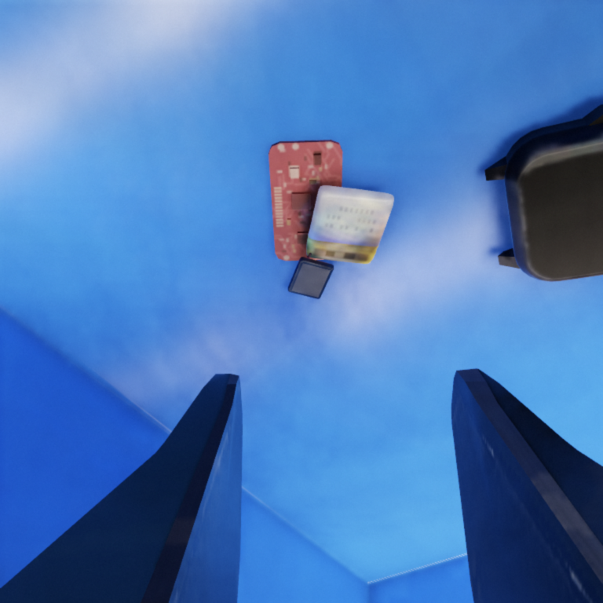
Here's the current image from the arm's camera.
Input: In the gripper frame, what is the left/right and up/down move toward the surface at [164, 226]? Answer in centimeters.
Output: You'd move 4.2cm to the left and 3.3cm up.
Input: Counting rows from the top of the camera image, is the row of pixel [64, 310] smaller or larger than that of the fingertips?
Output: The row number is smaller for pixel [64, 310].
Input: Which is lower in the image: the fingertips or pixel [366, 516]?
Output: In the image, pixel [366, 516] appears lower than the fingertips.
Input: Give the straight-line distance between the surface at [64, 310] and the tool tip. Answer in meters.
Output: Around 0.087m, I'd say.
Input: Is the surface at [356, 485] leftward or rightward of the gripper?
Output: Right, that's it.
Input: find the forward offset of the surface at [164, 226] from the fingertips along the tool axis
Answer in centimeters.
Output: 3.8cm or so.
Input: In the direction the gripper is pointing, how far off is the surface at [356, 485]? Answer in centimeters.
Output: 7.9cm forward.
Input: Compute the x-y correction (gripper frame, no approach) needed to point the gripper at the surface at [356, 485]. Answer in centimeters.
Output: You'd move 1.0cm to the right and 7.0cm down.
